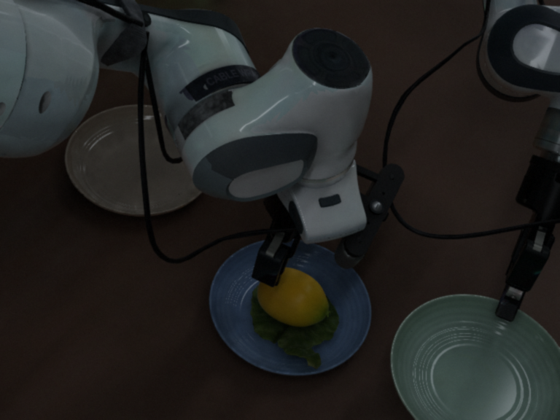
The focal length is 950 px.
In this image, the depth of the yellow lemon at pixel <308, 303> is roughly 110.5 cm.
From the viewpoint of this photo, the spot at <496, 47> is 101.8 cm away.
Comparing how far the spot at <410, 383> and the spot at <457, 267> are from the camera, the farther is the spot at <457, 267>.
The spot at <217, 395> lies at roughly 108.7 cm from the camera.
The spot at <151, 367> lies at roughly 110.0 cm from the camera.
